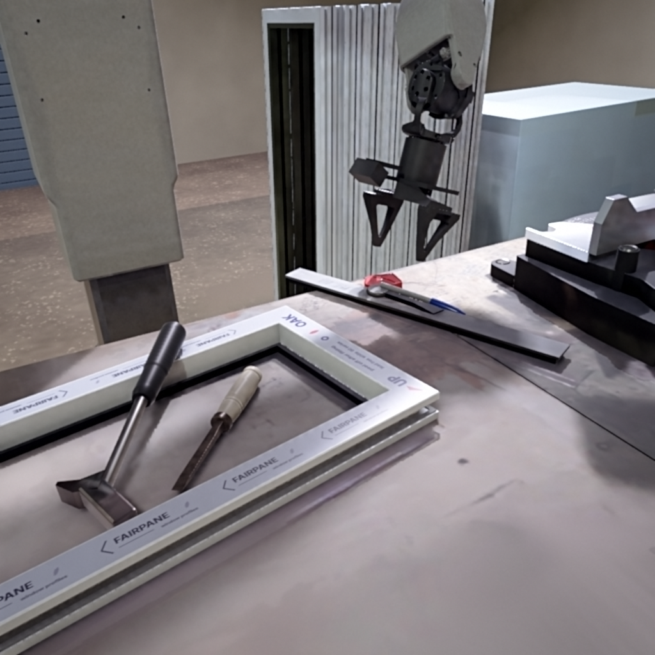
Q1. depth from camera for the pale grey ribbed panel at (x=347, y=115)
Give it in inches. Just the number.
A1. 61.1

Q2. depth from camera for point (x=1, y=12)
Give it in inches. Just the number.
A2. 28.5

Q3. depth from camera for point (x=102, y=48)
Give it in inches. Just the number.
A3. 31.0

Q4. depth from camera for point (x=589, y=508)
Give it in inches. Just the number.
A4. 19.1

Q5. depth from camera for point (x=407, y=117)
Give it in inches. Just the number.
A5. 64.2

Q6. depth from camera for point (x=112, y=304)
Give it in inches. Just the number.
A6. 37.1

